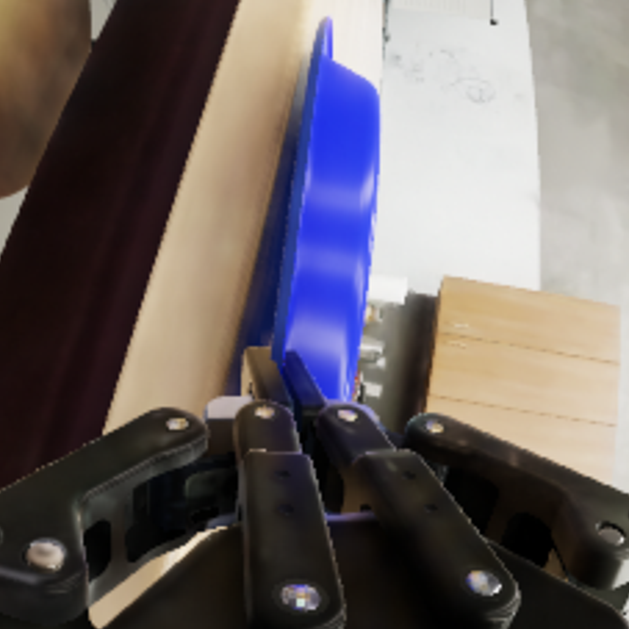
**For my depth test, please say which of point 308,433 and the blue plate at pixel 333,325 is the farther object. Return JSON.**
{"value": "blue plate at pixel 333,325"}

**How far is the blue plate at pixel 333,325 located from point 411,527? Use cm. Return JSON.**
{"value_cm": 9.3}

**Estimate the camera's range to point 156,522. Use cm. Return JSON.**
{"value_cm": 11.8}

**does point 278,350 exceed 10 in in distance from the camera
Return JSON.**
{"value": false}

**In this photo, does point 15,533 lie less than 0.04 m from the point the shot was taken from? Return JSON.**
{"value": false}

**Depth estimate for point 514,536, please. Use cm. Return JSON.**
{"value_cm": 12.4}

